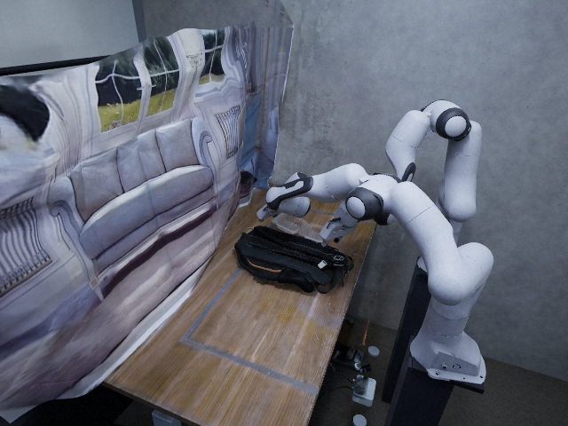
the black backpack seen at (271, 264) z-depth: 1.49 m.
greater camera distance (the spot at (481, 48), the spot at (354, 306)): The spot at (354, 306).
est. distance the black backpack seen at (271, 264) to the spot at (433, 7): 1.33 m.
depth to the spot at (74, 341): 0.96 m.
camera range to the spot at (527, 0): 1.51 m.
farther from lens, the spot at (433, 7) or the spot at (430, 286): The spot at (433, 7).
